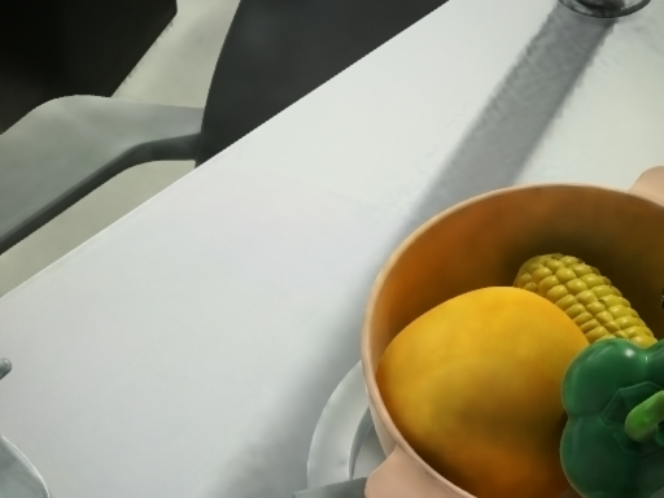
Estimate the camera's range to the spot at <126, 136>.
96.4 cm
I want to know how far the spot at <633, 34> is from the camera.
67.1 cm
How much farther than the spot at <234, 282> is the spot at <12, 138> from the camera?
36.2 cm
Camera distance of the spot at <328, 398>?
56.4 cm
